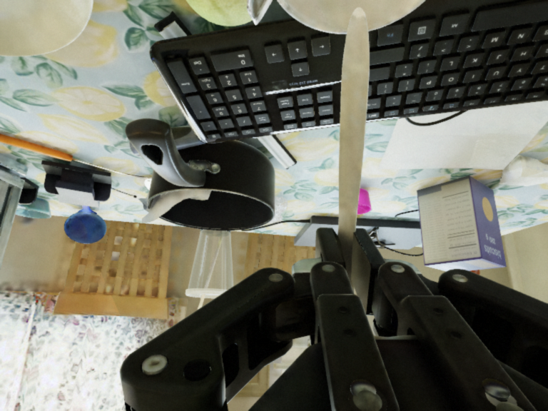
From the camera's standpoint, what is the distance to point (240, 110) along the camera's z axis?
14.19 inches

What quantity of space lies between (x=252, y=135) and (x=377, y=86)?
0.139m

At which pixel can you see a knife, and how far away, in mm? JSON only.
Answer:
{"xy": [352, 113], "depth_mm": 155}

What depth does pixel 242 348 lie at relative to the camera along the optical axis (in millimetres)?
104

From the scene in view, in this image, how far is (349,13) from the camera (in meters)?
0.201

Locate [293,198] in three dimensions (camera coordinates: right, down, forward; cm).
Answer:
(3.9, -1.5, 72.2)

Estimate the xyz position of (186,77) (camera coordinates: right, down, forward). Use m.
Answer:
(-0.076, -0.112, 0.321)

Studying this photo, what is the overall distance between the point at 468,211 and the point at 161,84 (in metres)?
0.492

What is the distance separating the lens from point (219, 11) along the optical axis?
227 millimetres

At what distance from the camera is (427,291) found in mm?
110

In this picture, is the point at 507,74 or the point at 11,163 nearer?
the point at 507,74

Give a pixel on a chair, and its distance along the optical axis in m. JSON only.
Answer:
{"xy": [149, 303], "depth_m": 1.526}

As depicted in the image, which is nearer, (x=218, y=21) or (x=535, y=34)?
(x=218, y=21)

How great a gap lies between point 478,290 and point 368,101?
274 mm

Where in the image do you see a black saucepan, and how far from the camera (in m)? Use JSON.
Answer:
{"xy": [227, 203], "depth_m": 0.643}

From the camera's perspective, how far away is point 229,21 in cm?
23.8

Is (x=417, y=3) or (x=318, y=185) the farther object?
(x=318, y=185)

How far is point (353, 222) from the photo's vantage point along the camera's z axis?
0.525 ft

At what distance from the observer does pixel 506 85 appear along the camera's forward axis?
338 mm

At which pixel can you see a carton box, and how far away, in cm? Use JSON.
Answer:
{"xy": [464, 215], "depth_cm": 59.0}

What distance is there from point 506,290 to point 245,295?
0.079 metres
